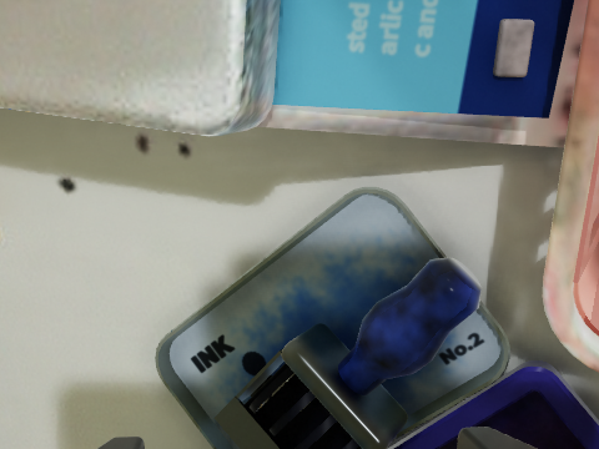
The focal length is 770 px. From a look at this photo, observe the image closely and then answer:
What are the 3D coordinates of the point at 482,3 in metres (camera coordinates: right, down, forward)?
(0.038, -0.046, 0.162)

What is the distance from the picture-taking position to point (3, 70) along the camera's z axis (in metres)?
0.159

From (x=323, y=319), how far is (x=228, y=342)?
0.035 metres

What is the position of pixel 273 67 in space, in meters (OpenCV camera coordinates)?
(-0.005, -0.031, 0.154)

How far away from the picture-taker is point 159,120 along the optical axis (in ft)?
0.491

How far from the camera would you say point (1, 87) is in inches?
6.29

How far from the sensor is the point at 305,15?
15.6cm

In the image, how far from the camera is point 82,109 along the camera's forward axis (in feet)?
0.507

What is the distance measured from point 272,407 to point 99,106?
113mm

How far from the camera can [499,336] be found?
217 millimetres

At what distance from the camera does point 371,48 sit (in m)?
0.160

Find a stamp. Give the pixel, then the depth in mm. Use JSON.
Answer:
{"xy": [411, 329], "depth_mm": 205}

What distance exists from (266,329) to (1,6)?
0.433ft

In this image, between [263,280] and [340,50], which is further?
[263,280]

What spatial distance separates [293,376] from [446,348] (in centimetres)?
4.6

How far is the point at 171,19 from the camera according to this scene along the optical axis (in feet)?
0.470

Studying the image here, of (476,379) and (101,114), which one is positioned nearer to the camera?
(101,114)

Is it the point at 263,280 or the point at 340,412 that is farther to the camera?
the point at 263,280
